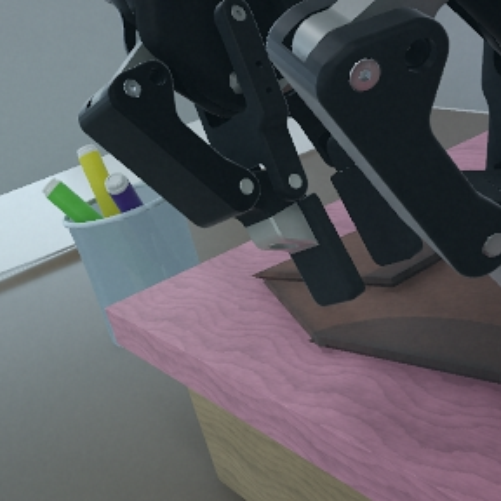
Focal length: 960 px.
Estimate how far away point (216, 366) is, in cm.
36.6
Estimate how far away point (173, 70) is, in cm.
32.0
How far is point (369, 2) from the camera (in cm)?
16.2
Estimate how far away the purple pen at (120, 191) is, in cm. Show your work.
True size ≈ 2.9 cm
Endpoints: (109, 174), (132, 208)
Apparent size = √((132 − 109)² + (208 − 174)²) = 41 px
Depth = focal length × true size ÷ apparent size = 960 × 2.9 ÷ 41 = 67.9 cm
